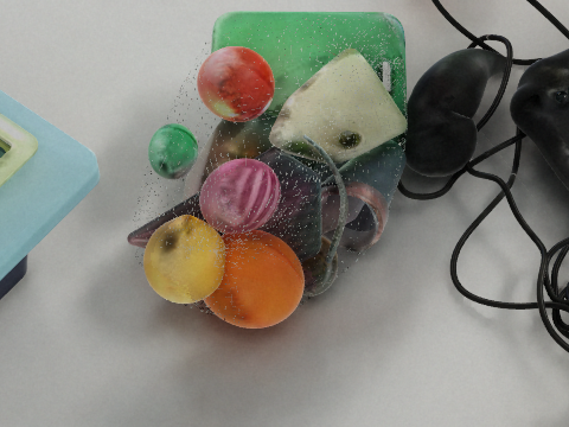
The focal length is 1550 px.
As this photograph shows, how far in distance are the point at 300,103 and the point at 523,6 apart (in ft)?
0.770

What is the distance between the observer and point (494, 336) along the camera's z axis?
0.935 meters

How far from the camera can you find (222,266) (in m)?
0.895

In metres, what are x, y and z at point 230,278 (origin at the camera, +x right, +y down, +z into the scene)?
(-0.031, 0.037, 0.896)

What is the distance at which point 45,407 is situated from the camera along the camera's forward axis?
0.903m

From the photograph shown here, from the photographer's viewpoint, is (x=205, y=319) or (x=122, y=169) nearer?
(x=205, y=319)

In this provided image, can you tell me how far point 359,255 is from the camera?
96.7 centimetres

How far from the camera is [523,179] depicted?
3.290 feet

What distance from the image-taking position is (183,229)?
0.894 meters

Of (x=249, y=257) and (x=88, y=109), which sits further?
(x=88, y=109)

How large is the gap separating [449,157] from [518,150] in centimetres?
6.3

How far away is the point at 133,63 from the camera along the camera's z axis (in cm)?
105.5

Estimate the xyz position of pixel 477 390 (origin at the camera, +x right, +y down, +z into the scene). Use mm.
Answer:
(113, 104, 914)

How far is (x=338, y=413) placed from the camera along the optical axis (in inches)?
35.58

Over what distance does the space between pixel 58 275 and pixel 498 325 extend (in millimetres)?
271

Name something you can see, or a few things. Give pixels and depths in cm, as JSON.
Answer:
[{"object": "toy dish rack", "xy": [27, 146], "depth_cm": 87.8}]

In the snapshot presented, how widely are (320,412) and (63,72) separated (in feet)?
1.009

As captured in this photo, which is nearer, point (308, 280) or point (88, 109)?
point (308, 280)
